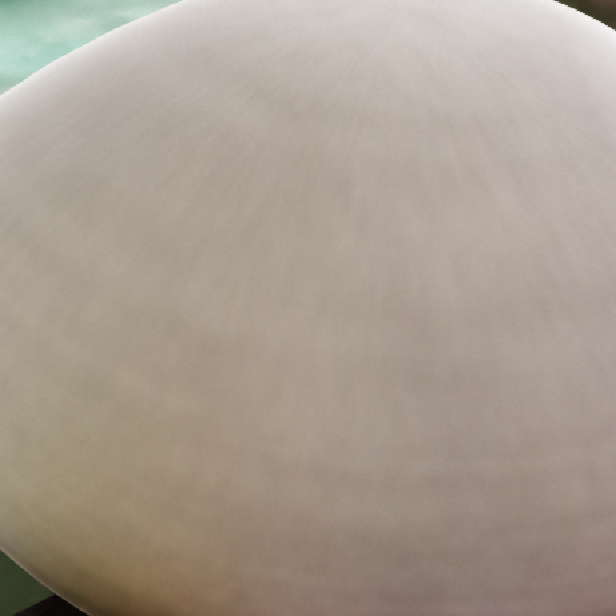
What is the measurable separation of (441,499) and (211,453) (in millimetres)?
25

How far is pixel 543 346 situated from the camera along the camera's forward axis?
59 millimetres

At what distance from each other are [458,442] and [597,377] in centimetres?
1.8

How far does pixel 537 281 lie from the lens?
2.48 inches

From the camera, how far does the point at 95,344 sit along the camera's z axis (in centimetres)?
6.8

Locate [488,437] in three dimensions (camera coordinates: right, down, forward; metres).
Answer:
(0.020, 0.014, 0.056)

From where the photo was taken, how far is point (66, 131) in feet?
0.293

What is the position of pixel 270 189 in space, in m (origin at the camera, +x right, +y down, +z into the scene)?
(-0.004, -0.013, 0.072)

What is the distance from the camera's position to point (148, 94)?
88mm

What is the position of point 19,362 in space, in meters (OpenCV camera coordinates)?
(-0.034, 0.008, 0.071)

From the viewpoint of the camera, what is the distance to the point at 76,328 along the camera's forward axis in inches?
2.74

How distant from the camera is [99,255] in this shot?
73mm

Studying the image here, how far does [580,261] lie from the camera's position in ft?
0.212

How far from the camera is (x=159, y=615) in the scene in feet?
0.189

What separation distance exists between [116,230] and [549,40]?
7.1 cm
